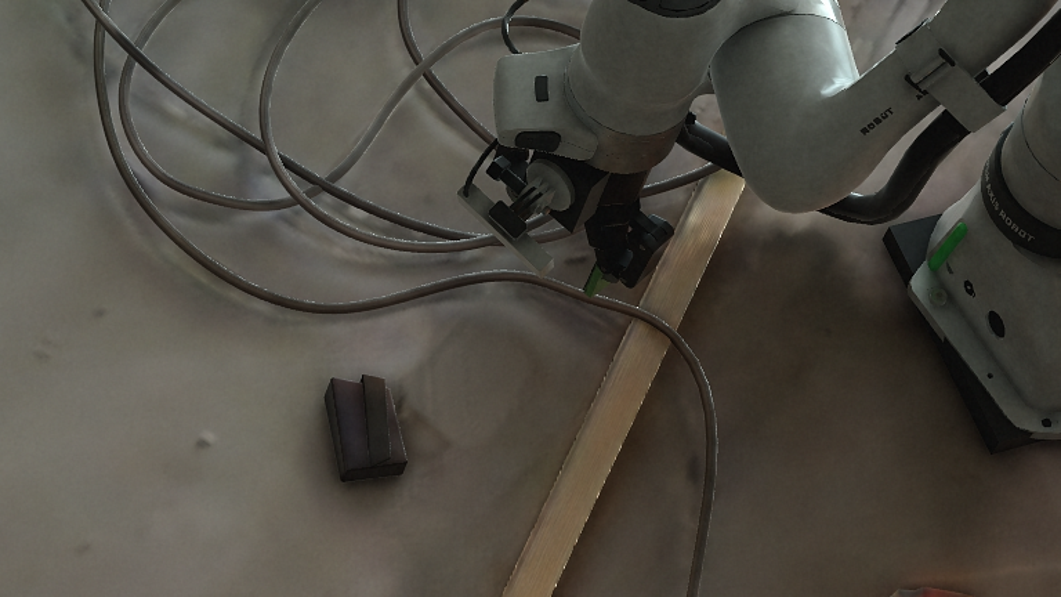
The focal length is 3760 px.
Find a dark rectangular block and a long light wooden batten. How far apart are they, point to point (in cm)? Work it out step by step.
Dark rectangular block: at (352, 419), depth ~ 276.8 cm
Long light wooden batten: at (578, 476), depth ~ 278.9 cm
Difference across the image ~ 17.1 cm
Depth difference = 278.9 - 276.8 = 2.1 cm
Total distance = sqrt(difference across the image**2 + depth difference**2) = sqrt(17.1**2 + 2.1**2) = 17.2 cm
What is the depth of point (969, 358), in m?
2.918
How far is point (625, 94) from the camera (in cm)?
248.7
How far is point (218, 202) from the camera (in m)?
2.859
